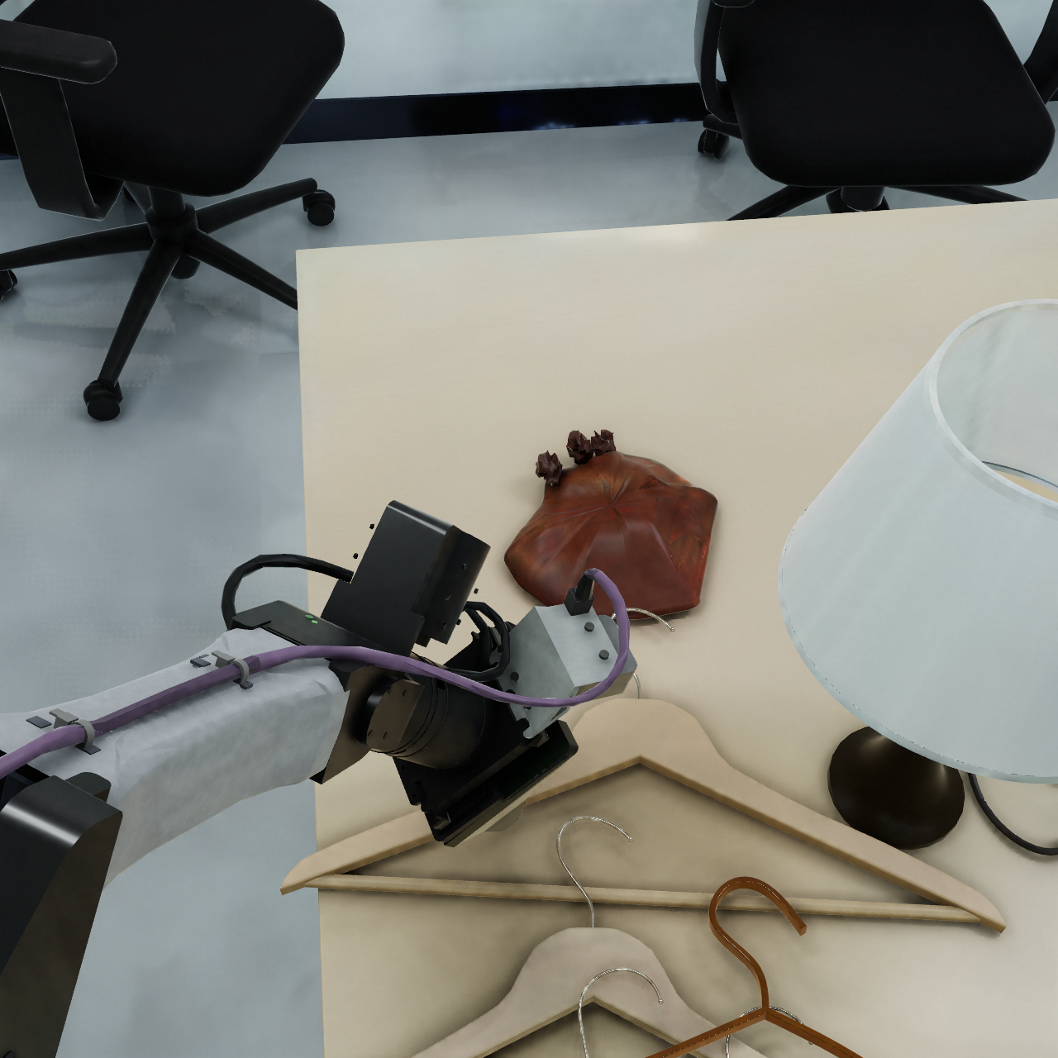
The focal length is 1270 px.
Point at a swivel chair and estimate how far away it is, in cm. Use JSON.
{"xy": [78, 127], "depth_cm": 180.8}
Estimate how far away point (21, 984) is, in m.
0.375
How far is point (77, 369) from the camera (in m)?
2.158
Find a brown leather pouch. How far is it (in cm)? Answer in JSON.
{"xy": [580, 520], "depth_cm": 96.7}
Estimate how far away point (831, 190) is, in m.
2.318
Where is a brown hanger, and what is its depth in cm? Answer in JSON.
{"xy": [725, 1027], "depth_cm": 72.5}
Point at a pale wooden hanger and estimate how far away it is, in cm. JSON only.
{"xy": [679, 747], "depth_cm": 86.3}
